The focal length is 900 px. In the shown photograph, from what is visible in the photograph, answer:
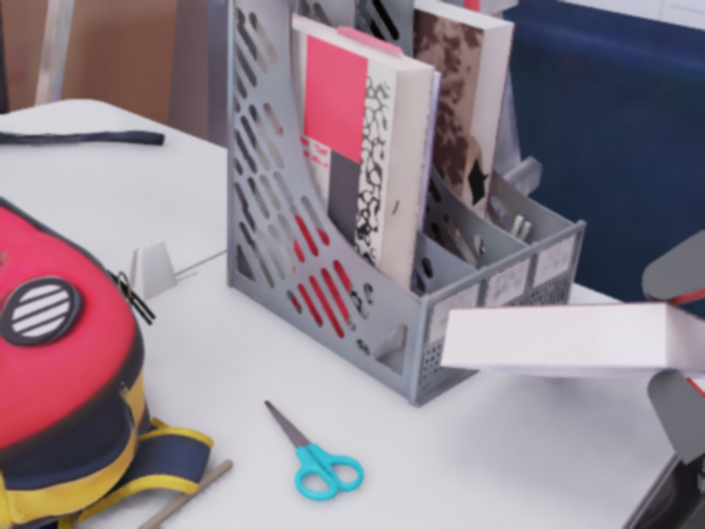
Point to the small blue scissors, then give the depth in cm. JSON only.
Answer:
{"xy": [306, 449], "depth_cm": 69.2}

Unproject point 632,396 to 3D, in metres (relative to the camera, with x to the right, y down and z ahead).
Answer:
(0.249, 0.117, 0.798)

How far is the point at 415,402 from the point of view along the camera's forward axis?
75.8cm

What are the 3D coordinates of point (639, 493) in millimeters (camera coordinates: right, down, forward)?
(220, 176, 687)

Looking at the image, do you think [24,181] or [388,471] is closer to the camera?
[388,471]

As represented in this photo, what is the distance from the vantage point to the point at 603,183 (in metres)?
1.761

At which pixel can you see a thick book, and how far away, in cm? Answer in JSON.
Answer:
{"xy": [530, 350], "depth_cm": 58.9}

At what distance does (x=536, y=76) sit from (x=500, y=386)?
111.5cm

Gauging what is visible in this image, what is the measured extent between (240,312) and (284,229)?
0.307 ft

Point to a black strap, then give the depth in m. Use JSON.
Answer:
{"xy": [29, 139], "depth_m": 1.178}

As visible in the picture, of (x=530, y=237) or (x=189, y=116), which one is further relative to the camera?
(x=189, y=116)

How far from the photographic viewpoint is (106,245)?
3.176 ft

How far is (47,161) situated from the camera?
115.1 cm

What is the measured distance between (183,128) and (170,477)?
1.757m

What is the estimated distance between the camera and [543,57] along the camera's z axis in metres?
1.739

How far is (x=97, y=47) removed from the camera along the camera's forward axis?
1691 mm

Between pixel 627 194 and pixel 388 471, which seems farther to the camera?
pixel 627 194

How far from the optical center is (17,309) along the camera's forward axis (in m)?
0.639

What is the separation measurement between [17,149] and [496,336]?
0.809m

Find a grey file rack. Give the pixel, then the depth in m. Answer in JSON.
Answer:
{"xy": [554, 243], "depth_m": 0.825}

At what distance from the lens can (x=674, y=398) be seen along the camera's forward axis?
55.3 cm
